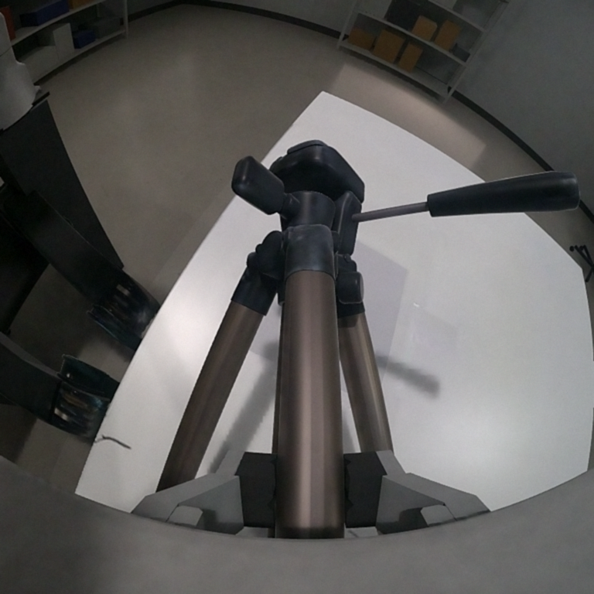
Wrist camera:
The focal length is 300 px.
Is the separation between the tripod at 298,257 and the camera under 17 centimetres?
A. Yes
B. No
A. Yes

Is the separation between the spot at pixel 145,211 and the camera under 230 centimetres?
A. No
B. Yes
B. Yes

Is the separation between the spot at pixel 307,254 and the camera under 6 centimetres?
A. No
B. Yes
A. No

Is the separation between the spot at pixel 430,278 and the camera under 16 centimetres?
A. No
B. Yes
A. No

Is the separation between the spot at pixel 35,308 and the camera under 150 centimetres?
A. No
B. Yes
B. Yes

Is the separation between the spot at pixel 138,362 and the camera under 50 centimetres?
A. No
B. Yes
B. Yes

